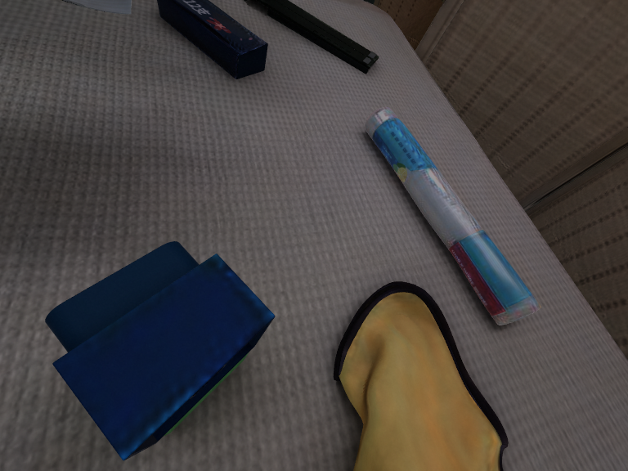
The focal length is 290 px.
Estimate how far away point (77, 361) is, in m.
0.09
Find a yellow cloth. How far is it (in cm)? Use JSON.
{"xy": [405, 396], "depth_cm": 20.6}
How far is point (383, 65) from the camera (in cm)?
57.1
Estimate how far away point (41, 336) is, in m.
0.19
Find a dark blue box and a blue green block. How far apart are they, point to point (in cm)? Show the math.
Dark blue box: at (208, 36), depth ≈ 38.7 cm
Blue green block: at (133, 386), depth ≈ 9.3 cm
Difference across the image ≈ 33.0 cm
Depth difference = 38.7 - 9.3 = 29.4 cm
Total distance = sqrt(difference across the image^2 + depth difference^2) = sqrt(33.0^2 + 29.4^2) = 44.2 cm
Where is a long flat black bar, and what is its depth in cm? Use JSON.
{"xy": [303, 19], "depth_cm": 53.3}
